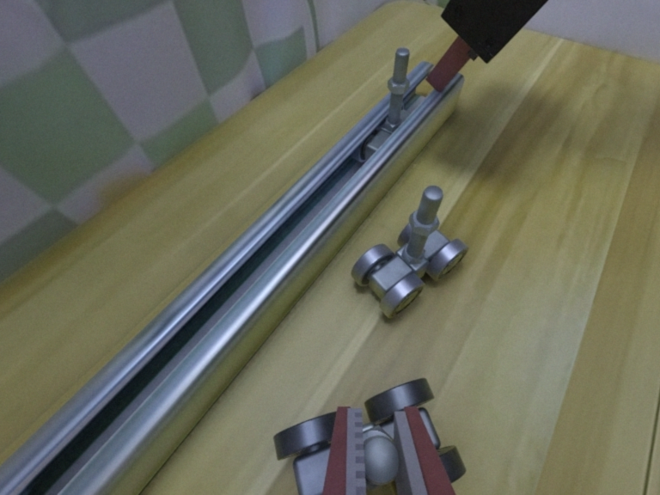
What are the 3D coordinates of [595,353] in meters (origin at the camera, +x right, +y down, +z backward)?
(0.183, 0.073, -0.203)

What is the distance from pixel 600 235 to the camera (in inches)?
9.85

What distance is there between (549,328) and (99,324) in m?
0.32

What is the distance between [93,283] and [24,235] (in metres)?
0.07

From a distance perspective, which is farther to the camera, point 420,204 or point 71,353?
point 71,353

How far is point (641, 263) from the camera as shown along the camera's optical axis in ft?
0.77

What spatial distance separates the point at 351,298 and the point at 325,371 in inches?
2.15

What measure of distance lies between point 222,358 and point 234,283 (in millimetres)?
74

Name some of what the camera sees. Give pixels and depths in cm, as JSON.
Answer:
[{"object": "silver pulley", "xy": [420, 236], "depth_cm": 19.0}, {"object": "silver metal rail", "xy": [86, 445], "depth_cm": 19.8}]

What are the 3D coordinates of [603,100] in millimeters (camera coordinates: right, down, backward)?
(318, -170, -341)

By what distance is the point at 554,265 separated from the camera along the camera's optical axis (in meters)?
0.24

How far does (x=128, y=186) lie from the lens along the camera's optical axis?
31.9 cm

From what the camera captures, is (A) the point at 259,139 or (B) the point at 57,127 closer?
(B) the point at 57,127

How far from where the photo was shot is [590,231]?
25.3 cm

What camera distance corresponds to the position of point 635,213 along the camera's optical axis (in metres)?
0.26

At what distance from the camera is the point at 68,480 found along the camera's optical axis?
0.621 feet

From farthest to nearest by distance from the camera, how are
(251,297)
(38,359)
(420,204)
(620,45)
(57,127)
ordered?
(620,45)
(57,127)
(38,359)
(251,297)
(420,204)

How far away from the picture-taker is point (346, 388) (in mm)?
204
